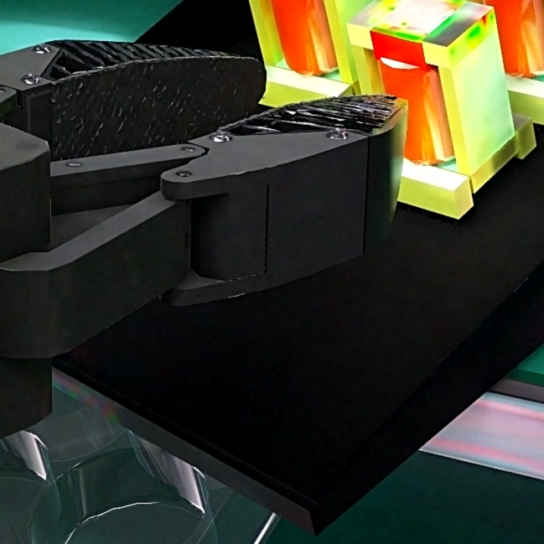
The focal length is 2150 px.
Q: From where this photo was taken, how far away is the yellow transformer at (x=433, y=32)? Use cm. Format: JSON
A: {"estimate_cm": 53.1}
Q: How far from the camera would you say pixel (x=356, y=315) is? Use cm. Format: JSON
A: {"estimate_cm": 53.1}
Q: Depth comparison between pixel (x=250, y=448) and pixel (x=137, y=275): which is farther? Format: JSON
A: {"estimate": "pixel (x=250, y=448)"}
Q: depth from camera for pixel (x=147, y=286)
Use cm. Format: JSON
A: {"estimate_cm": 41.9}
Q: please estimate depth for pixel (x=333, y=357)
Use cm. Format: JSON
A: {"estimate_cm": 52.0}
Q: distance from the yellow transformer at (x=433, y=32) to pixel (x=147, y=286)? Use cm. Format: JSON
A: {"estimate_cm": 14.3}
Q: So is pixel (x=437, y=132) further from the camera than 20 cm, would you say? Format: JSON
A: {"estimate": true}
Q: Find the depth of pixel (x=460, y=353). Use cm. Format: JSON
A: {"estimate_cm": 49.2}
